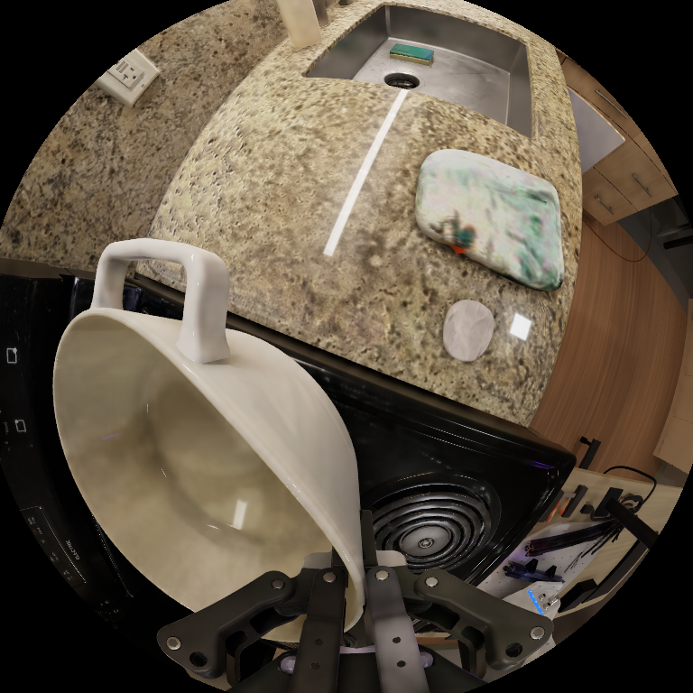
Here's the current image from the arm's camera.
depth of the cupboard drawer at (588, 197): 71 cm
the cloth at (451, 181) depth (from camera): 22 cm
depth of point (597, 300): 94 cm
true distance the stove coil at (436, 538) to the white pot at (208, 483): 24 cm
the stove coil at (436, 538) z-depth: 20 cm
